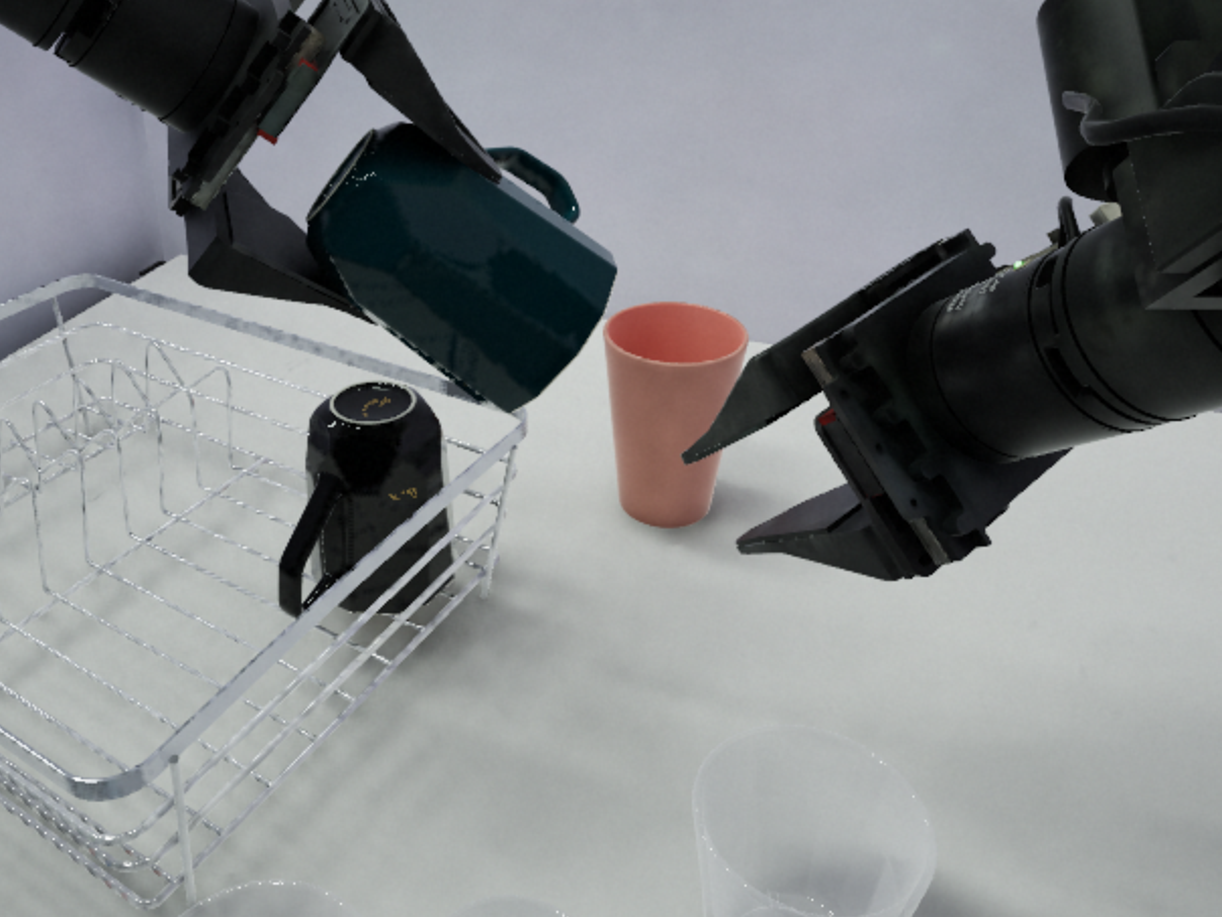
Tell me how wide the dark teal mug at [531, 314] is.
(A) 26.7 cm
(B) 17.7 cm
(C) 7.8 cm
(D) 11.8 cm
D

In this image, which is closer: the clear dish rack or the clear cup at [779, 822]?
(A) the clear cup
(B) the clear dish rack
B

